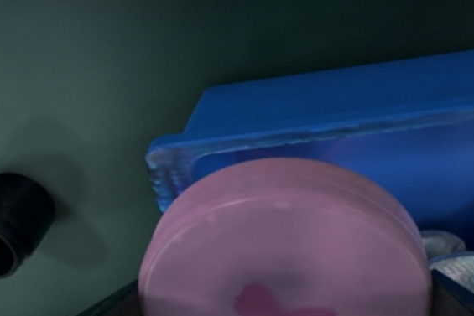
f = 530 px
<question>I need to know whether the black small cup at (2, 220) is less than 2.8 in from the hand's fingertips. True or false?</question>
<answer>false</answer>
